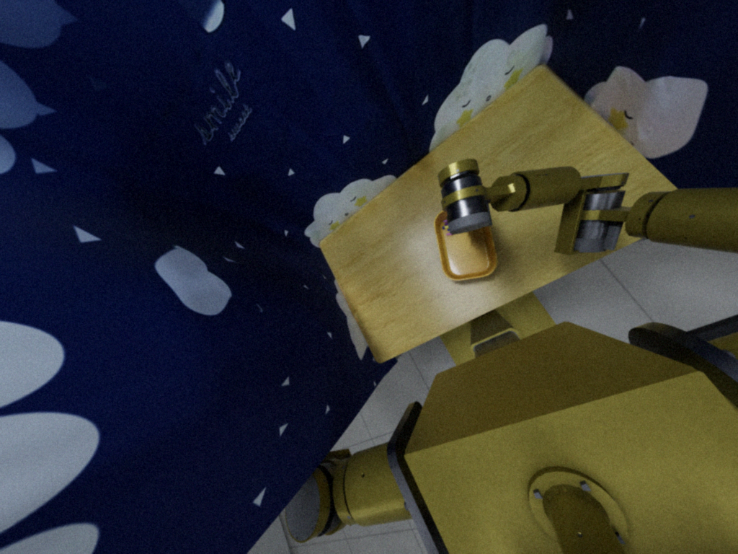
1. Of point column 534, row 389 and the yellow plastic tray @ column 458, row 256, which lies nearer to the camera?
point column 534, row 389
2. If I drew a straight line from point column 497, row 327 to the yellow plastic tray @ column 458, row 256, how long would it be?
~26.7 centimetres
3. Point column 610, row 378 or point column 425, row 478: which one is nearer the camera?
point column 610, row 378
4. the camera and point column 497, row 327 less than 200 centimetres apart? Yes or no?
yes
